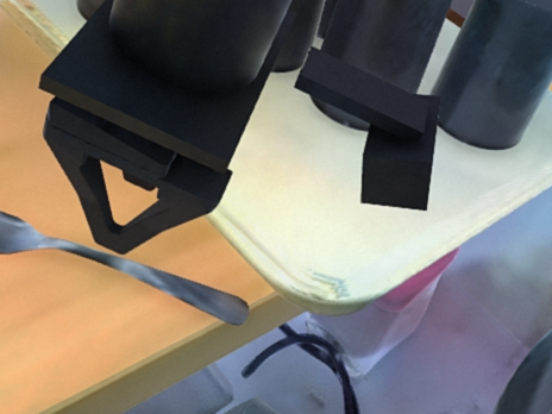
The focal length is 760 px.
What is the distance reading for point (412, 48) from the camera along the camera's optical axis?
453 mm

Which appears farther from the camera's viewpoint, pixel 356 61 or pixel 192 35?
pixel 356 61

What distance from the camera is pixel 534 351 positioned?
36.1 cm

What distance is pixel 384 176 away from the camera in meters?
0.268

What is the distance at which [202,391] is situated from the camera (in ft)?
1.833

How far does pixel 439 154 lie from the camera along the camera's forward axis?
0.496m

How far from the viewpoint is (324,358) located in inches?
24.49

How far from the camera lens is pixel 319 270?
402 mm

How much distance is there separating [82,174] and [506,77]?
0.294 meters

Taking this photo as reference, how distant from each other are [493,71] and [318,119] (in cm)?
11.3

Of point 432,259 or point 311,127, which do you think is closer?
point 432,259

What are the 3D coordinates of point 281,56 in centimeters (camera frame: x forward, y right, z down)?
(50.9, 0.4, -10.1)

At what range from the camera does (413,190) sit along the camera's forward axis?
0.885 ft

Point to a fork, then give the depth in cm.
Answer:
[14,233], 37.9 cm

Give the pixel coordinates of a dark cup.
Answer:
(505, 51)

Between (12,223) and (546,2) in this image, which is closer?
(12,223)

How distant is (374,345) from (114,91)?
0.417 m

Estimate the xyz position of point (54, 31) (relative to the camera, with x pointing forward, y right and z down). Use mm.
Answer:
(499, -147, -116)

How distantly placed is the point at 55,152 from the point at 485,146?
32.1 cm
